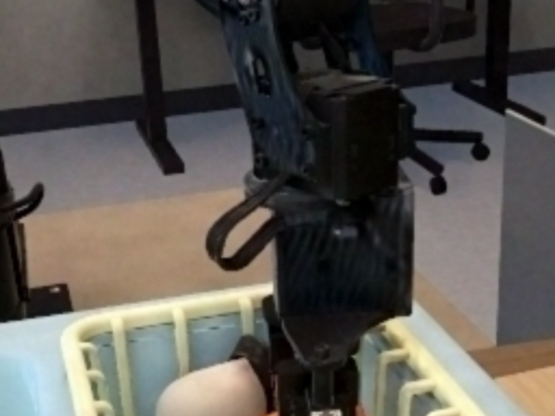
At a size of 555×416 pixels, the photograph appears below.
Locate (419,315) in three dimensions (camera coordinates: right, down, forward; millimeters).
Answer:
(59, 45, 437)

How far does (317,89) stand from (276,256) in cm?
6.1

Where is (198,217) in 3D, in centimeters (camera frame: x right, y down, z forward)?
(-7.6, 1.0, 101.2)

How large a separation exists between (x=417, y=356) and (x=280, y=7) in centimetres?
14.1

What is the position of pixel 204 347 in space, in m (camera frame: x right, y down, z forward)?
(-0.031, 0.060, 0.447)

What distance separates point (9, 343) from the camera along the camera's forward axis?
0.431 m

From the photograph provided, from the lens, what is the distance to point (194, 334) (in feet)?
1.455

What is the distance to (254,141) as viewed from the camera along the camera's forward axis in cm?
34.2

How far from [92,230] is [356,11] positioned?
26.70 inches

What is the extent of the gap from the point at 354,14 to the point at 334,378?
0.121 m

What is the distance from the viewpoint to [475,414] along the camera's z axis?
345mm

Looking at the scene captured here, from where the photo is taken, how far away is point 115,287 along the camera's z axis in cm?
86.2

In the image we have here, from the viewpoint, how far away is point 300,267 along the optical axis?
1.164 feet

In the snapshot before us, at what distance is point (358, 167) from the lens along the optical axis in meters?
0.328

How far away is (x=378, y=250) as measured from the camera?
355 mm

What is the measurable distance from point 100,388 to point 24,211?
315mm

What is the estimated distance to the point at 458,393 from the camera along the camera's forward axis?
359mm

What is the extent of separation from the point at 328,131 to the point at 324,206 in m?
0.033
